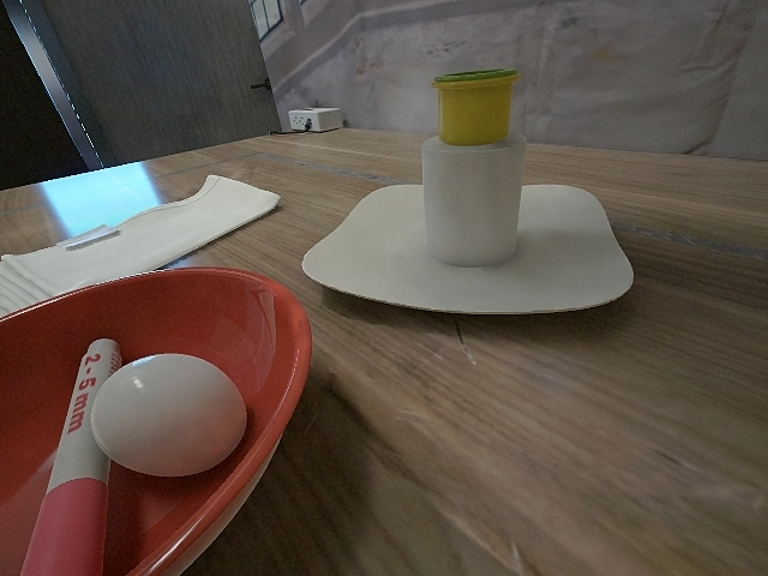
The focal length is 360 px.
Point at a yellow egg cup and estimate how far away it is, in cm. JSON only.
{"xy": [475, 115], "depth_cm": 21.8}
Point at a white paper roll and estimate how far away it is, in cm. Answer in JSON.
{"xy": [486, 228], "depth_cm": 24.5}
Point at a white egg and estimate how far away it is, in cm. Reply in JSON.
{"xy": [154, 417], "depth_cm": 12.1}
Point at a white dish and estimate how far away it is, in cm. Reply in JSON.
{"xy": [381, 245], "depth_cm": 30.5}
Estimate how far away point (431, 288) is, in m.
0.239
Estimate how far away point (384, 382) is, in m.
0.182
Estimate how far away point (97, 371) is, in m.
0.157
